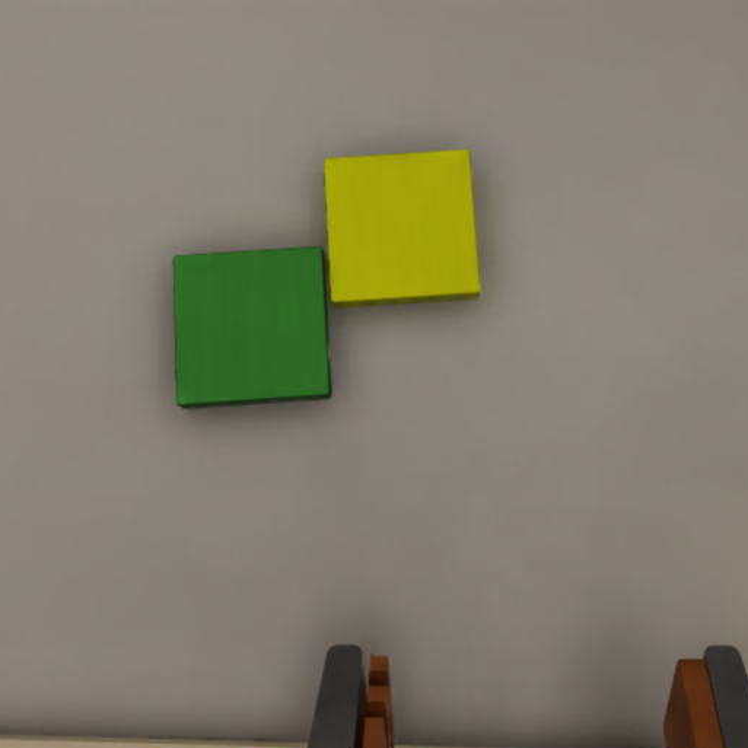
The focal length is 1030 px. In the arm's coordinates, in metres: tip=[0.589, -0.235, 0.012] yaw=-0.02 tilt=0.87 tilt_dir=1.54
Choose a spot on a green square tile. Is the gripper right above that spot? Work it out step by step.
Green square tile: pixel (241, 359)
Going straight down, the gripper lands at: (510, 668)
Offset right in the image ≈ -0.043 m
Offset up in the image ≈ 0.049 m
Image right, in the arm's axes = (cos(yaw), sin(yaw)) = (cos(-0.02), sin(-0.02)) = (1.000, -0.020)
Image up, in the arm's axes = (-sin(yaw), cos(yaw)) = (0.020, 1.000)
Move = offset right · image right + offset up · image up = -0.043 · (1.000, -0.020) + 0.049 · (0.020, 1.000) = (-0.042, 0.050) m
Target = tip + move = (0.589, -0.235) + (-0.042, 0.050) = (0.547, -0.185) m
Length of the move = √((-0.042)² + 0.050²) = 0.065 m
Lined up (within 0.02 m)? 0.065 ≥ 0.02, so no
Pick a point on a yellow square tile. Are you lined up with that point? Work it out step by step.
Yellow square tile: pixel (391, 239)
Going straight down, the gripper lands at: (510, 668)
Offset right in the image ≈ -0.019 m
Offset up in the image ≈ 0.070 m
Image right, in the arm's axes = (cos(yaw), sin(yaw)) = (cos(-0.02), sin(-0.02)) = (1.000, -0.020)
Image up, in the arm's axes = (-sin(yaw), cos(yaw)) = (0.020, 1.000)
Move = offset right · image right + offset up · image up = -0.019 · (1.000, -0.020) + 0.070 · (0.020, 1.000) = (-0.018, 0.070) m
Target = tip + move = (0.589, -0.235) + (-0.018, 0.070) = (0.571, -0.165) m
Length of the move = √((-0.018)² + 0.070²) = 0.072 m
Lined up (within 0.02 m)? 0.072 ≥ 0.02, so no
